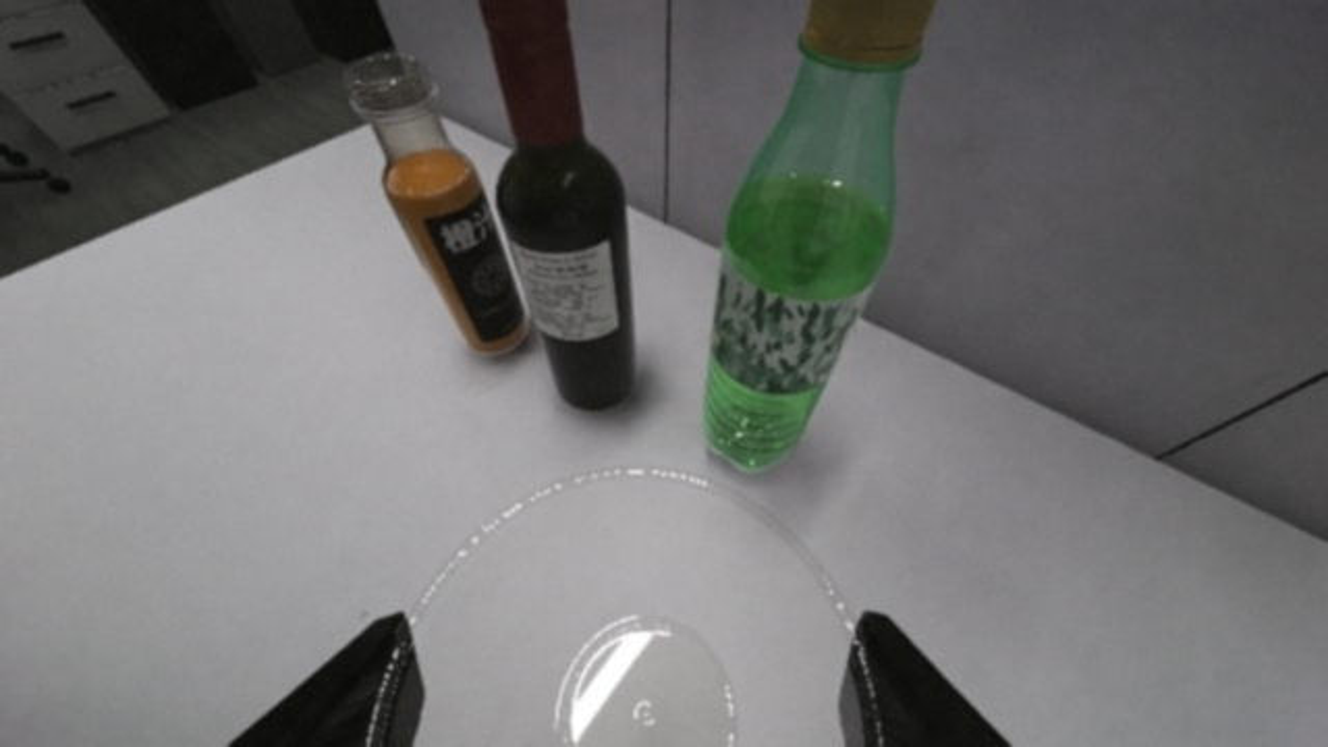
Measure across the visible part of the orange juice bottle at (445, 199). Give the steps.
Physical span: about 4.9 cm
Edge pixels: (398, 221), (481, 183)
Apparent span = sqrt((481 - 398)^2 + (221 - 183)^2) = 91 px
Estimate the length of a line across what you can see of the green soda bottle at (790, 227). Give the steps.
Physical span: about 5.8 cm
Edge pixels: (726, 216), (892, 245)
Apparent span = sqrt((892 - 726)^2 + (245 - 216)^2) = 169 px
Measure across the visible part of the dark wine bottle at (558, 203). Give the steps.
Physical span: about 5.8 cm
Edge pixels: (496, 209), (626, 197)
Apparent span = sqrt((626 - 496)^2 + (209 - 197)^2) = 131 px
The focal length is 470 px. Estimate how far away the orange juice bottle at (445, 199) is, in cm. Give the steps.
Distance from the camera = focal length * physical span / apparent span = 470 * 4.9 / 91 = 25.3 cm
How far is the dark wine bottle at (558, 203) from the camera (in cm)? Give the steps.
Distance from the camera = focal length * physical span / apparent span = 470 * 5.8 / 131 = 20.8 cm
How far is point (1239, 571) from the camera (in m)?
0.26
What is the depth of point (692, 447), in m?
0.31
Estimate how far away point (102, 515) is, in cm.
27.9
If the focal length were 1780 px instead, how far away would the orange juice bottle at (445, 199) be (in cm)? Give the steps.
Distance from the camera = focal length * physical span / apparent span = 1780 * 4.9 / 91 = 95.8 cm
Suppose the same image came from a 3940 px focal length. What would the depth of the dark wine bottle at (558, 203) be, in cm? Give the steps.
Distance from the camera = focal length * physical span / apparent span = 3940 * 5.8 / 131 = 174.4 cm
